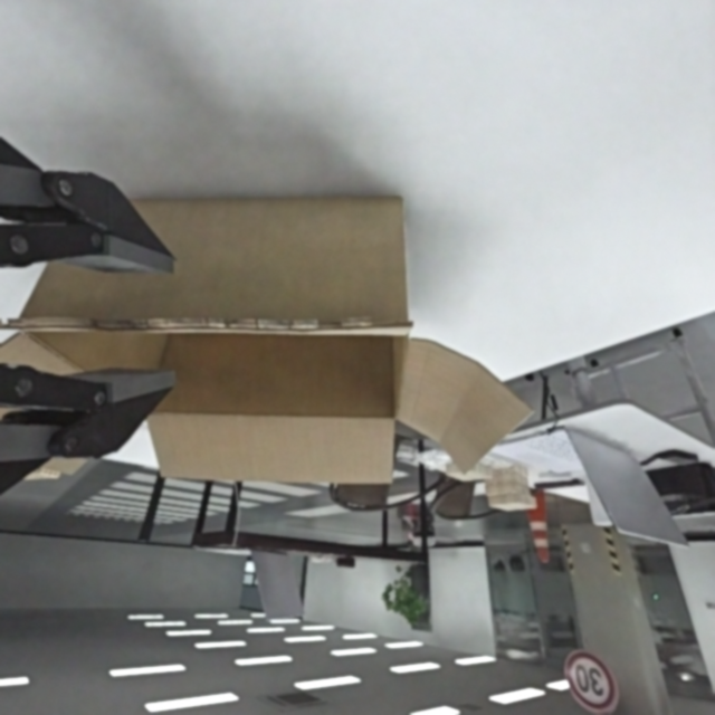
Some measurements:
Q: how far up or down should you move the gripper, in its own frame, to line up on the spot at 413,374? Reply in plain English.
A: I'd say 31 millimetres down.
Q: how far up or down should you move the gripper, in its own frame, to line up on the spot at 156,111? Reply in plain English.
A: I'd say 114 millimetres up.
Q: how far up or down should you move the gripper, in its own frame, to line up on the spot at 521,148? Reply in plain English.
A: I'd say 99 millimetres up.
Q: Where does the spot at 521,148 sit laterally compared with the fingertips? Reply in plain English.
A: About 172 millimetres to the right.
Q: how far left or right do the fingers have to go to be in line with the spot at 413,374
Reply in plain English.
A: About 114 millimetres to the right, I think.
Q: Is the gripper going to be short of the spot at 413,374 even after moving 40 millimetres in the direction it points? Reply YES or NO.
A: YES
